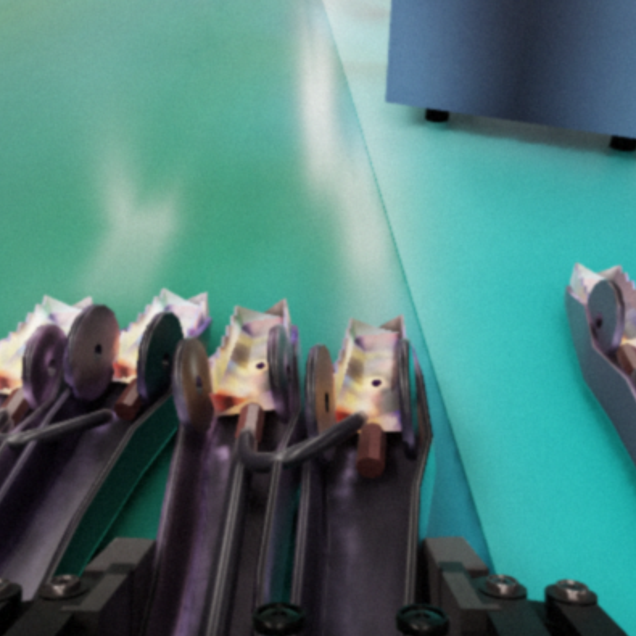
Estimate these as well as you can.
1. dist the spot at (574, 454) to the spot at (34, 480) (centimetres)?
13.9 cm
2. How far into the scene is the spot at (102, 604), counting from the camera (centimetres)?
9.1 cm
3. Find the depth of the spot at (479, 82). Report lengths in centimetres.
38.2 cm
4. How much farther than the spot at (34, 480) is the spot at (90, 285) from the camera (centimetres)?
9.8 cm
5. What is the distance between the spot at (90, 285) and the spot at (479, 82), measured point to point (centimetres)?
26.2 cm
